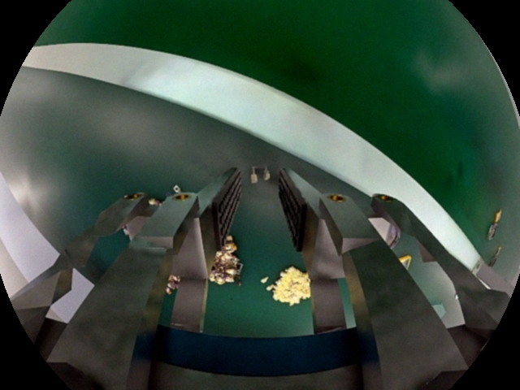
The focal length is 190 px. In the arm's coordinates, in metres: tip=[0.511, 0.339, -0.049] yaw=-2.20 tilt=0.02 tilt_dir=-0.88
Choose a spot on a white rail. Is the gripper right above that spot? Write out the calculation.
White rail: at (280, 119)
Going straight down, the gripper lands at: (260, 179)
Offset right in the picture ≈ 0.015 m
Offset up in the picture ≈ 0.047 m
Picture right, in the arm's axes = (cos(yaw), sin(yaw)) = (cos(-2.20), sin(-2.20)) = (-0.589, -0.808)
Picture up, in the arm's axes = (-sin(yaw), cos(yaw)) = (0.808, -0.589)
Move = offset right × picture right + offset up × picture up = 0.015 × (-0.589, -0.808) + 0.047 × (0.808, -0.589) = (0.029, -0.040) m
Target = tip + move = (0.511, 0.339) + (0.029, -0.040) = (0.540, 0.299) m
Distance to move = √(0.029² + (-0.040)²) = 0.049 m
Lined up (within 0.02 m)? 0.049 ≥ 0.02, so no
